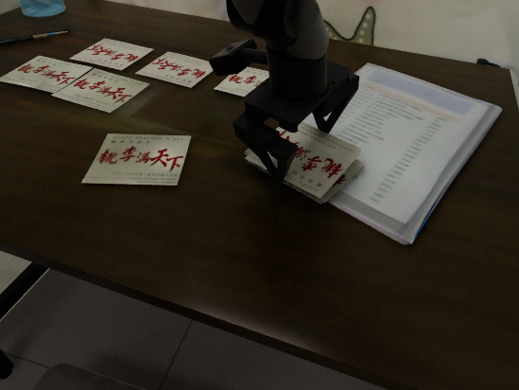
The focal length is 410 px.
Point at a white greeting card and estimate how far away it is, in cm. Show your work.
Pixel: (139, 163)
Edge pixels: (94, 158), (184, 160)
Span in the image = √((184 - 94)² + (160 - 158)²) = 90 px
Actual span ≈ 10.8 cm
Depth = focal length · actual span / span in the image = 410 · 10.8 / 90 = 49.2 cm
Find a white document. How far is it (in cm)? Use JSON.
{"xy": [383, 115], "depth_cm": 58.7}
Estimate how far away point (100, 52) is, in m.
0.71
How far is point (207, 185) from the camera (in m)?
0.47
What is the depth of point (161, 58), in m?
0.71
